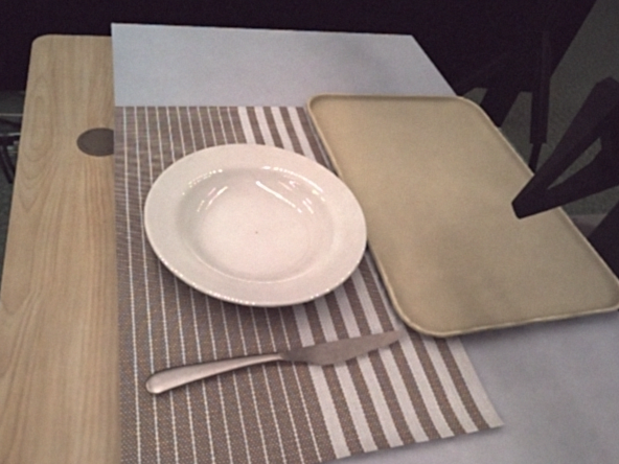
how much farther point column 300, row 139 is than point column 109, row 352	0.207m
distant one of the silver table knife at column 219, row 366, the beige tray at column 443, row 203	The beige tray
camera-to-white deep plate at column 303, row 217 distance	0.537m
point column 551, row 128/point column 50, row 191 farther from lens	Point column 551, row 128
